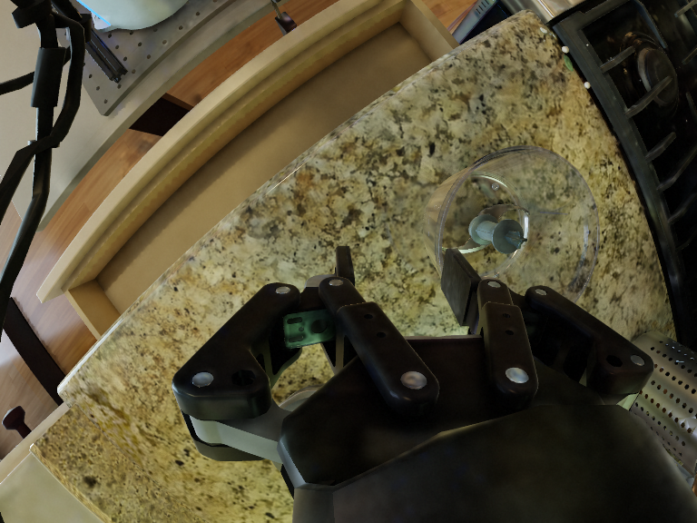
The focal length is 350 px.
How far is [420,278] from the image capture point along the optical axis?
332 millimetres

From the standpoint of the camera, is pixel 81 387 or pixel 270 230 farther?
pixel 81 387

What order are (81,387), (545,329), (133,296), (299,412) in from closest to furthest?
(299,412) → (545,329) → (81,387) → (133,296)

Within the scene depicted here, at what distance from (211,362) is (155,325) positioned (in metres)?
0.31

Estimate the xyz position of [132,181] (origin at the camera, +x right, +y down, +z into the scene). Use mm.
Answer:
(-248, -92, 345)

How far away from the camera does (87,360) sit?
1.125ft

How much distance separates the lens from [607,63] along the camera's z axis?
26.8 centimetres

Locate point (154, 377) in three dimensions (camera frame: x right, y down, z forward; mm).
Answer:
(-222, 132, 347)

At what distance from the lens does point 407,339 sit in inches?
3.91

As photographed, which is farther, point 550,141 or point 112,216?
point 112,216

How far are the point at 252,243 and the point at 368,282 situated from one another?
115 millimetres

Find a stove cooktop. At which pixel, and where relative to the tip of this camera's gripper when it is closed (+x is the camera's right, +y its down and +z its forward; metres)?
[658,213], offset (0.352, -0.059, 0.137)

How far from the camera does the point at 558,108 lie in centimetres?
30.1

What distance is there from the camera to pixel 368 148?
1.006ft

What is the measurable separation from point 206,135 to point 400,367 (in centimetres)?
37.4

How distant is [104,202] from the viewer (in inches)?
13.72

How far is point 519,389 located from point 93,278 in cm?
58.7

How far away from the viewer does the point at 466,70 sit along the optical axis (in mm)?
293
